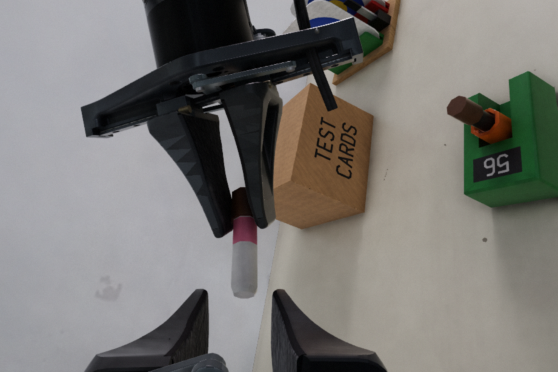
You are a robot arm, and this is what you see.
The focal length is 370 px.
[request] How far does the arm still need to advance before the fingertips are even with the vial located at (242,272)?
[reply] Along the tool axis, the vial located at (242,272) sits beyond the tool tip by 0.024 meters.
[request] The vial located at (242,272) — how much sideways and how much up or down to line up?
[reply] To point right at the vial located at (242,272), I need to shift 0.001 meters to the right and 0.007 meters up.
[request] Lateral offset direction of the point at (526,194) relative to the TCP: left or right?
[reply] To center on the point at (526,194), the arm must translate right.
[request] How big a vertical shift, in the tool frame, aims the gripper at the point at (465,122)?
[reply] In the wrist camera image, the vertical offset of the point at (465,122) from the gripper's pointing line is 0.075 meters up.
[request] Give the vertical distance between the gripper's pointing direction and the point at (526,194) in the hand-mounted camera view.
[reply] According to the wrist camera, the point at (526,194) sits relative to the claw's center line at 0.025 meters up.
